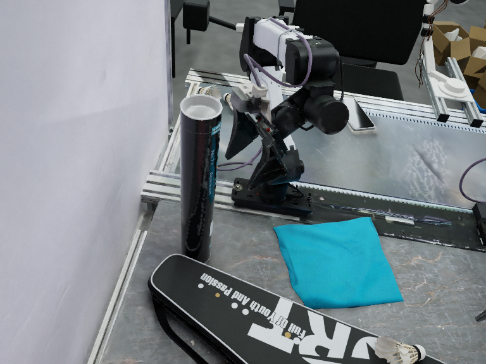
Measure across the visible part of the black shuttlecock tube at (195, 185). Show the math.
Physical span ≈ 6.3 cm
Edge pixels: (180, 185), (215, 187)
Span in the image = √((215 - 180)² + (187 - 185)²) = 35 px
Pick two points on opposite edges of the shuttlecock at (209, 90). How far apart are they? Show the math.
Physical span ≈ 7.9 cm
Edge pixels: (199, 87), (222, 95)
Span in the image = √((222 - 199)² + (95 - 87)²) = 24 px
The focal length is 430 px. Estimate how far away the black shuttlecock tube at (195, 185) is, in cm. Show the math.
Depth = focal length · physical span / span in the image = 430 · 6.3 / 35 = 77.4 cm
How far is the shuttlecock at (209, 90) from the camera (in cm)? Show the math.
Depth = focal length · physical span / span in the image = 430 · 7.9 / 24 = 141.5 cm
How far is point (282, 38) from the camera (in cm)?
78.5
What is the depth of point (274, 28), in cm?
83.3
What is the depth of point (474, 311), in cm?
89.6
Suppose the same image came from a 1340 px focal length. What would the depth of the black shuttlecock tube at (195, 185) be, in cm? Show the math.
Depth = focal length · physical span / span in the image = 1340 · 6.3 / 35 = 241.2 cm
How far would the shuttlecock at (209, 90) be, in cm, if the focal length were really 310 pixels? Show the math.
Depth = focal length · physical span / span in the image = 310 · 7.9 / 24 = 102.0 cm
